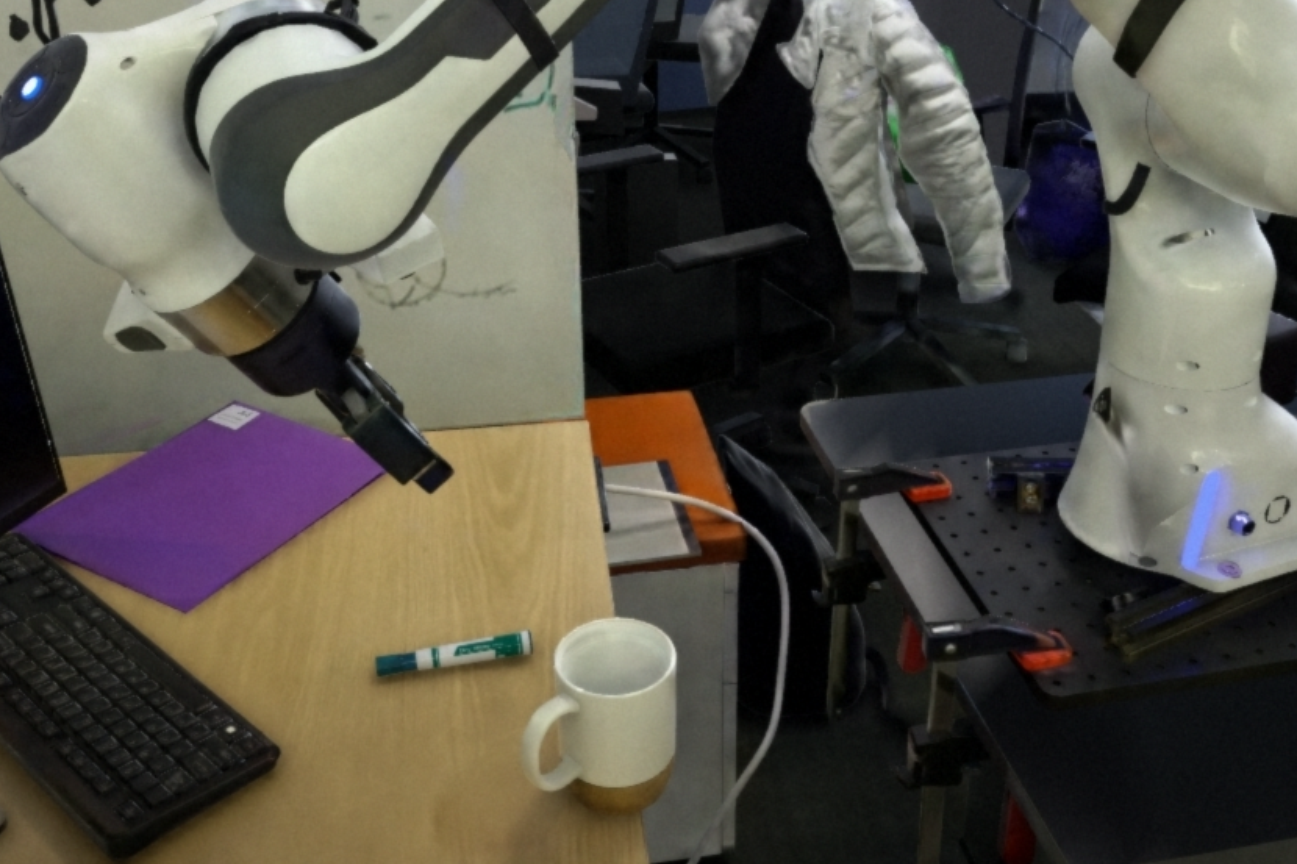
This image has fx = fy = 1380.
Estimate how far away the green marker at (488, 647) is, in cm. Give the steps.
Actual size ≈ 9.7 cm
Edges: (415, 659), (532, 641)
Size in pixels = sqrt((532 - 415)^2 + (659 - 641)^2) = 118 px
Depth = focal length * actual size / size in pixels = 1380 * 9.7 / 118 = 113.4 cm
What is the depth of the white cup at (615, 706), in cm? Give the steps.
Actual size ≈ 13.5 cm
Edges: (579, 801), (647, 623)
Size in pixels = sqrt((647 - 579)^2 + (801 - 623)^2) = 191 px
Depth = focal length * actual size / size in pixels = 1380 * 13.5 / 191 = 97.5 cm
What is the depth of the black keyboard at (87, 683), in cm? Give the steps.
Actual size ≈ 14.9 cm
Edges: (11, 757), (141, 631)
Size in pixels = sqrt((141 - 11)^2 + (757 - 631)^2) = 181 px
Depth = focal length * actual size / size in pixels = 1380 * 14.9 / 181 = 113.6 cm
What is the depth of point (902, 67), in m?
2.189
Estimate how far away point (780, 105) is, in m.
2.537
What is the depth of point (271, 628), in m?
1.203
